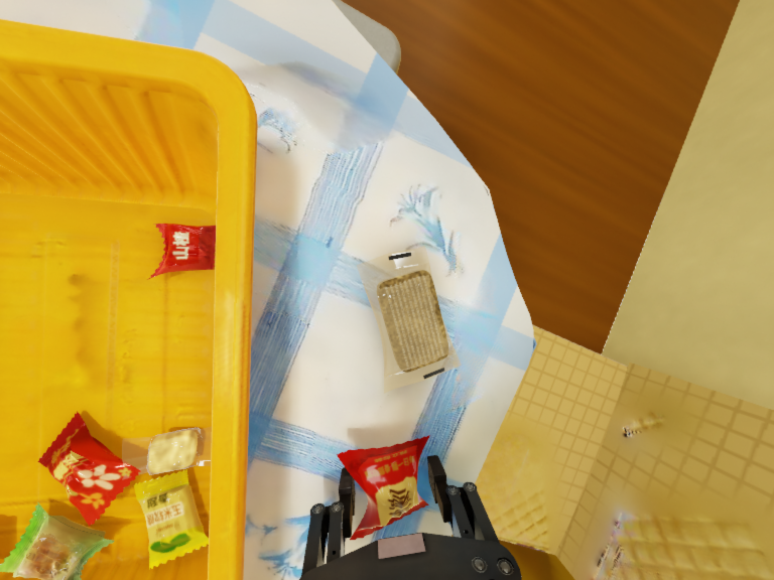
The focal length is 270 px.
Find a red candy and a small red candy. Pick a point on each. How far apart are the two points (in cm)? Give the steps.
Red candy: at (103, 469), depth ≈ 13.6 cm
Small red candy: at (188, 252), depth ≈ 13.8 cm
Gap in the image plane ≈ 11.9 cm
Depth gap = 13.8 - 13.6 = 0.2 cm
Straight-line distance = sqrt(gap in the image plane^2 + depth gap^2) = sqrt(11.9^2 + 0.2^2) = 11.9 cm
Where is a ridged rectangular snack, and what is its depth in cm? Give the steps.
Pixel: (412, 304)
Edges: (385, 254), (423, 380)
Apparent size = sqrt((423 - 385)^2 + (380 - 254)^2) = 132 px
Real size ≈ 8.4 cm
Distance from the camera = focal length * real size / apparent size = 270 * 8.4 / 132 = 17.2 cm
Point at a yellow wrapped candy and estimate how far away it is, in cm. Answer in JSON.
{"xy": [157, 502], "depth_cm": 14.4}
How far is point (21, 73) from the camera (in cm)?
9.2
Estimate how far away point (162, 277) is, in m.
0.152
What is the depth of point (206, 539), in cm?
15.4
